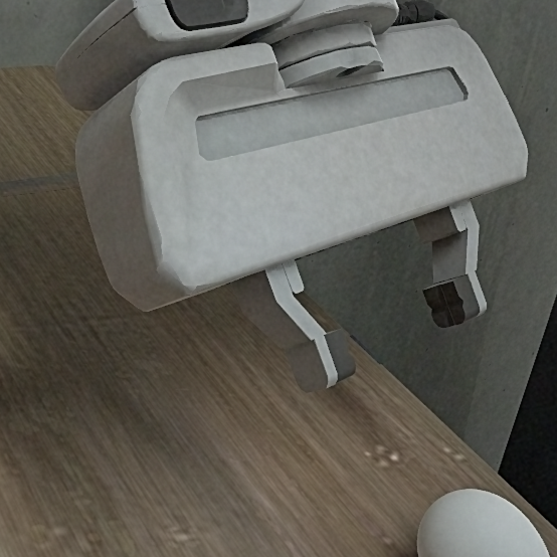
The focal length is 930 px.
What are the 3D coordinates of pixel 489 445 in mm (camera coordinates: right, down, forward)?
(358, 285, 1594)

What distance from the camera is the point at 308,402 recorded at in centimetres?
46.0

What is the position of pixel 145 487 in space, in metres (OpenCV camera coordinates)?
(-0.057, 0.089, 0.396)

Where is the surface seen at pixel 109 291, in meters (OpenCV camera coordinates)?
(-0.095, 0.007, 0.521)

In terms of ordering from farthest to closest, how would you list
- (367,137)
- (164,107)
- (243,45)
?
(367,137)
(243,45)
(164,107)

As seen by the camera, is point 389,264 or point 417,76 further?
point 389,264

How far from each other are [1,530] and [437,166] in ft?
0.73

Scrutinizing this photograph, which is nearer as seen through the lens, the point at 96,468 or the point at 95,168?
the point at 95,168

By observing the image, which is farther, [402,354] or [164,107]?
[402,354]

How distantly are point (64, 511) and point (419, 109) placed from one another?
21.7 cm

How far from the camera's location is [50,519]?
1.227 ft

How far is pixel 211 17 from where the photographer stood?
11.70 inches

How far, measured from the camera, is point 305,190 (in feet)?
1.06

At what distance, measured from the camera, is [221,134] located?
0.31 metres

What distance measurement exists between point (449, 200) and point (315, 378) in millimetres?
96

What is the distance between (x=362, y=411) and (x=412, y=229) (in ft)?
2.51

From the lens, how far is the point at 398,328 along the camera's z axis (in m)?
1.29

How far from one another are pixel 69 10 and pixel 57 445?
1.680ft

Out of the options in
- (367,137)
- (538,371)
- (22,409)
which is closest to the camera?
(367,137)

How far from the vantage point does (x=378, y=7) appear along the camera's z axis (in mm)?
334

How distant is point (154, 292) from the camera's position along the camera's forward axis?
295 mm

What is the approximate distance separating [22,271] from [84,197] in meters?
0.23

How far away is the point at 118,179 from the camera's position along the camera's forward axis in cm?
29.4
